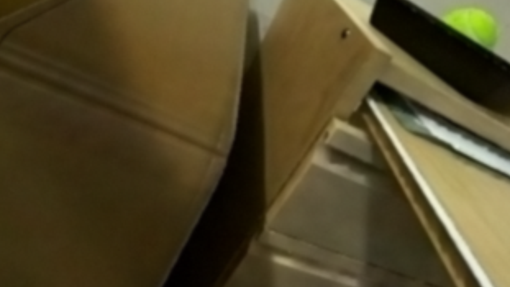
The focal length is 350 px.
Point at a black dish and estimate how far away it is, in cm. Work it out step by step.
Pixel: (494, 82)
Opposite edges: (443, 81), (470, 39)
Size in the image = sqrt((470 - 443)^2 + (81 - 39)^2) = 50 px
Real size ≈ 4.4 cm
Depth = focal length * real size / size in the image = 350 * 4.4 / 50 = 30.8 cm
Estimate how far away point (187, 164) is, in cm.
14.6
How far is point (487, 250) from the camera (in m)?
0.192
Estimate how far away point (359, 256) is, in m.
0.415
